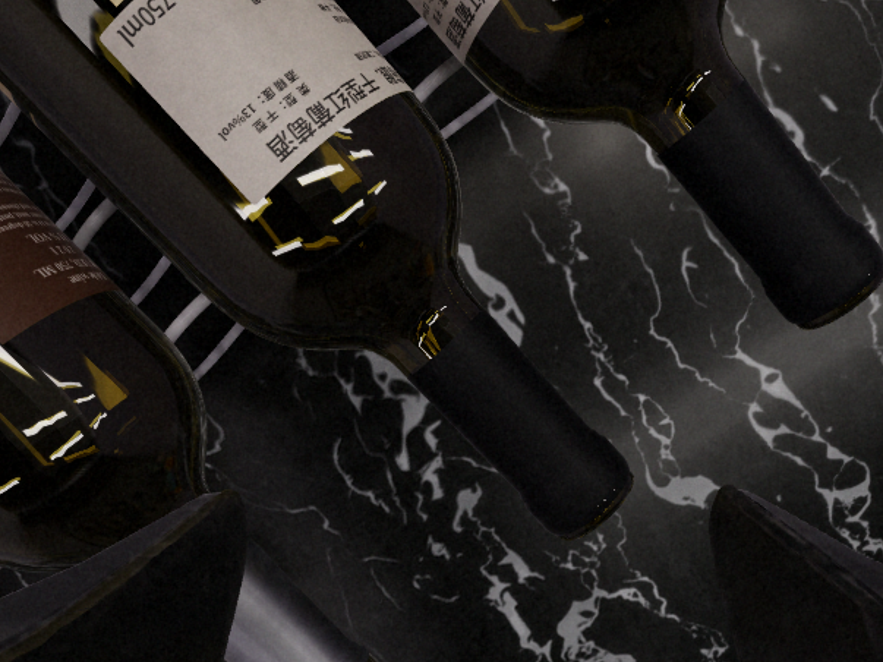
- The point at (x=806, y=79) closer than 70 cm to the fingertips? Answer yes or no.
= Yes.
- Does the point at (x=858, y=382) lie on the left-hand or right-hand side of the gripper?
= right
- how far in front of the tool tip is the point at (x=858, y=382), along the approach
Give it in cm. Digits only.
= 16.8
